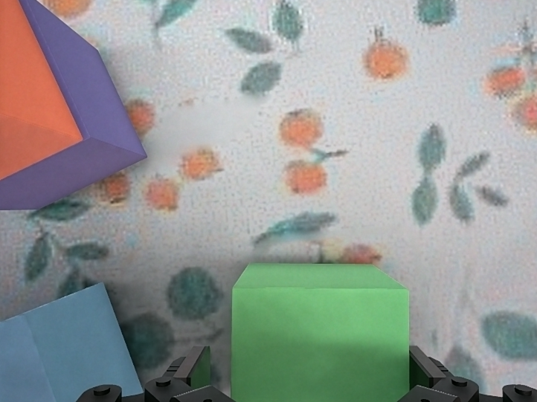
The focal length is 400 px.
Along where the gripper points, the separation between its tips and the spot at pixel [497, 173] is 4.3 cm.
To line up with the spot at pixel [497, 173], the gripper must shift right.
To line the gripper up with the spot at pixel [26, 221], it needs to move 15.9 cm left.
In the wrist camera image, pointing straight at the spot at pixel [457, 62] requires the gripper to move up.
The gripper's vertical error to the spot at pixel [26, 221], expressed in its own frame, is 6.4 cm up.
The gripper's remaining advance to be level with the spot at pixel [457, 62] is 4.3 cm.
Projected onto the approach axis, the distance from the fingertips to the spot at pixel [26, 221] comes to 4.5 cm.
